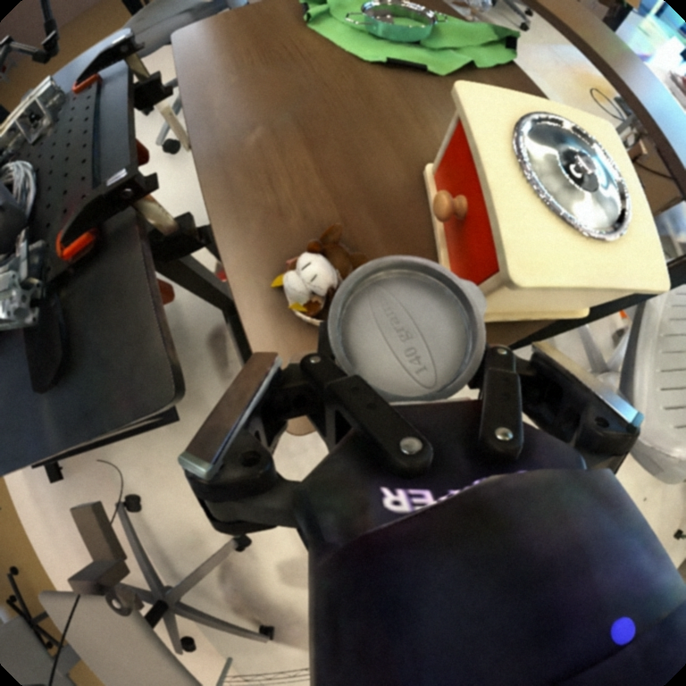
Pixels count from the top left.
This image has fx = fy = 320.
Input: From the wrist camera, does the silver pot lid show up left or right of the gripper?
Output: right
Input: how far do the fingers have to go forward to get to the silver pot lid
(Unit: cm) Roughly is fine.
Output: 2
